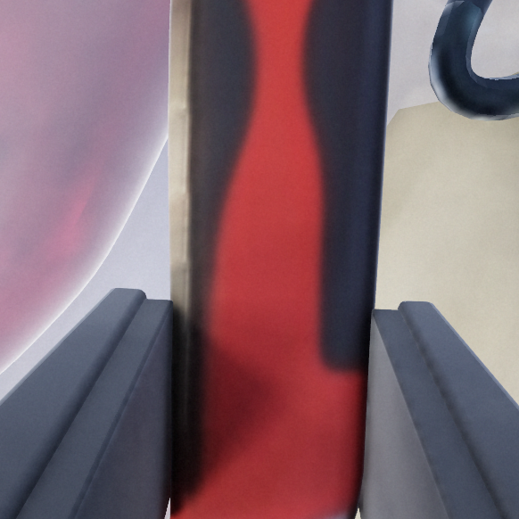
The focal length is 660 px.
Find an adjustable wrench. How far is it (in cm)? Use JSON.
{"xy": [275, 432], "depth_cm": 6.9}
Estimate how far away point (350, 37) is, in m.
0.070
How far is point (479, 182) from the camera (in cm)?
15.8
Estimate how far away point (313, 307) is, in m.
0.069
